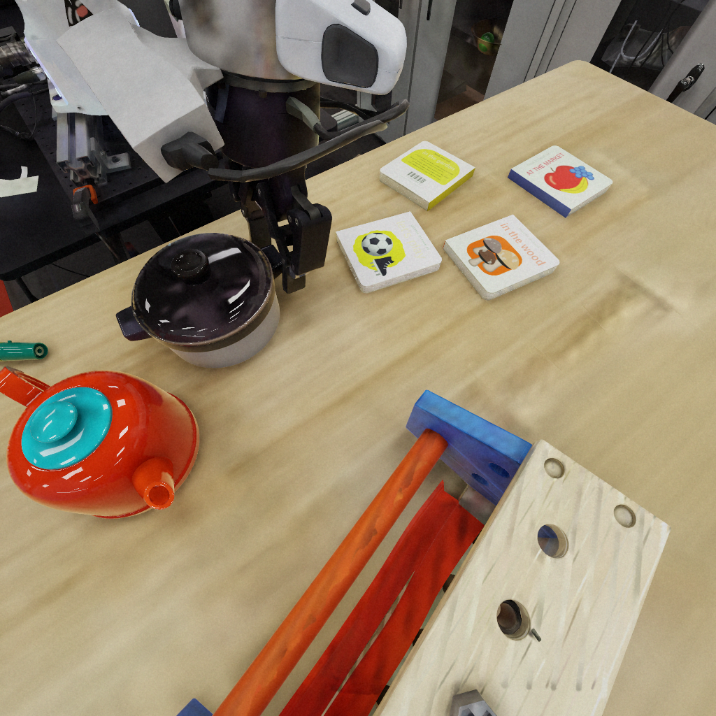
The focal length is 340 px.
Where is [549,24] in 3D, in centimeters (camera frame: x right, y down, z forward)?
(55.2, -96.1, 97.7)

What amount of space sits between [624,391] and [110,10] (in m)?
0.486

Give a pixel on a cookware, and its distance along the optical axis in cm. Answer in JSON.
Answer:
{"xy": [197, 305], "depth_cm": 28.7}

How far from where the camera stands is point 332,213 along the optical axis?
441mm

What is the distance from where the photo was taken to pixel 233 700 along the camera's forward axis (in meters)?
0.178

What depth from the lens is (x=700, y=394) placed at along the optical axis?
32.7 cm

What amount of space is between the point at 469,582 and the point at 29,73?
81.7 centimetres

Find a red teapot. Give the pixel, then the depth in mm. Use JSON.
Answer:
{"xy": [140, 464], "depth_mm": 236}

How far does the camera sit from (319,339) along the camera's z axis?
0.356 m

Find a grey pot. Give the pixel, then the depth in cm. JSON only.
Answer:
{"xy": [235, 345], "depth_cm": 31.1}

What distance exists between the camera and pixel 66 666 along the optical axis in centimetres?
23.8

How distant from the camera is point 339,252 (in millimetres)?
411

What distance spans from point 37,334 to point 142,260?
0.132 meters

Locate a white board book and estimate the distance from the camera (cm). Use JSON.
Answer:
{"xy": [430, 177], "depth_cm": 45.2}

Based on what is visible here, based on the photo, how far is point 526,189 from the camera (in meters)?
0.458

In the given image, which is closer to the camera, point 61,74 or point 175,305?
point 175,305

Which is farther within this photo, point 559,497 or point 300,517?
point 300,517

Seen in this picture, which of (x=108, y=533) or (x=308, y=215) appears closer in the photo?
(x=308, y=215)

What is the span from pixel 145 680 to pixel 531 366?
402 millimetres

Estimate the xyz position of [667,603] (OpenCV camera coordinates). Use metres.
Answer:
(0.231, 0.183, 0.253)

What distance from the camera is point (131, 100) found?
0.527 ft
